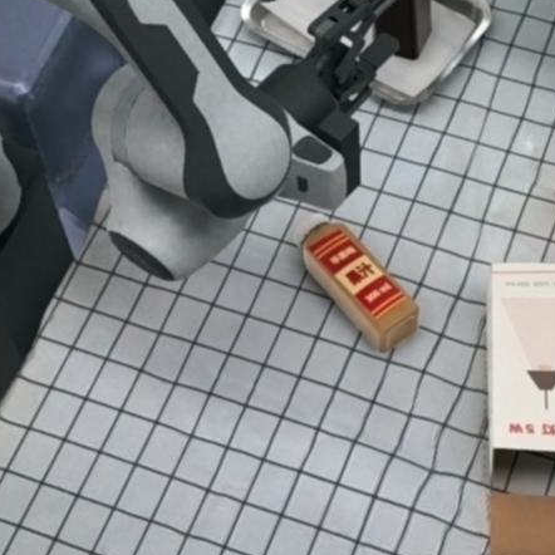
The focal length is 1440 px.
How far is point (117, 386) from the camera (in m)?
1.431
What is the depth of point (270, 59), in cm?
163.9
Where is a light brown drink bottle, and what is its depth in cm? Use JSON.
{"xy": [323, 249], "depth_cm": 144.7}
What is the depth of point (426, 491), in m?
1.364
